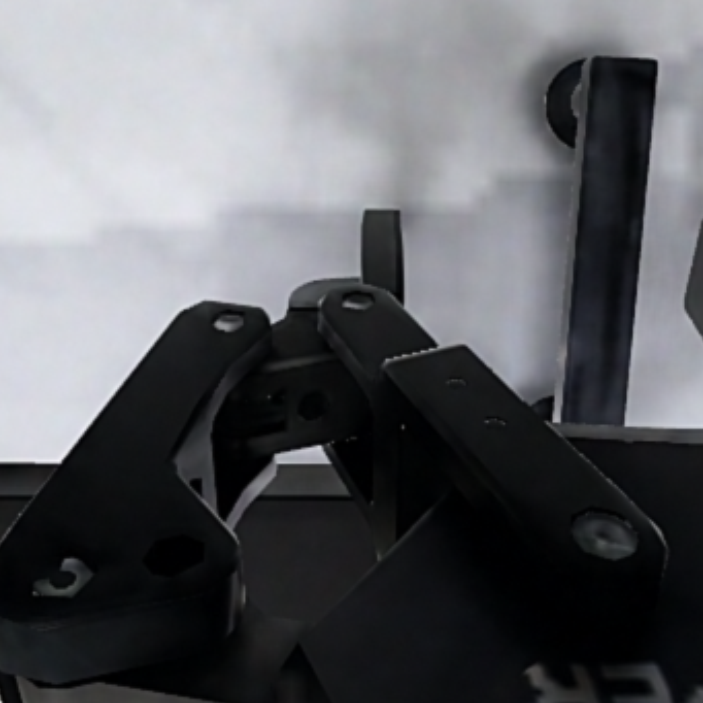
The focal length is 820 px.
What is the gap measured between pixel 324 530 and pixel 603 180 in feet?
0.32

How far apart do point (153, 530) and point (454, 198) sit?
0.386ft

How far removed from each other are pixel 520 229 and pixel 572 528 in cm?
11.5

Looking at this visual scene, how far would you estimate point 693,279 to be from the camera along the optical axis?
16.2 centimetres

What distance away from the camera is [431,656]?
72 millimetres

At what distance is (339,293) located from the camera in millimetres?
122

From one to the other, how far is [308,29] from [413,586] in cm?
13.1

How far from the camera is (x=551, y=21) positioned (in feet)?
0.56

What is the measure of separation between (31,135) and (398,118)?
3.13 inches

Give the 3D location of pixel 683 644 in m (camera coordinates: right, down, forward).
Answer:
(0.029, 0.025, 0.072)

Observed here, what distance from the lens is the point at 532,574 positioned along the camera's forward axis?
0.08 meters

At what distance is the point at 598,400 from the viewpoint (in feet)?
0.51

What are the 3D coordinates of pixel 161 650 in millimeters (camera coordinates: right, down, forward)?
(-17, 27, 77)

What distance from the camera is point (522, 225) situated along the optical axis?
7.09 inches

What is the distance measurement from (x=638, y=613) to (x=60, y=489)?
57mm

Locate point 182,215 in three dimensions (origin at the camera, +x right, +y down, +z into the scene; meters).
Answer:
(-0.037, -0.030, 0.180)

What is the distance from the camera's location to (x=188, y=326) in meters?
0.11

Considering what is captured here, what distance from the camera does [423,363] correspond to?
0.10m
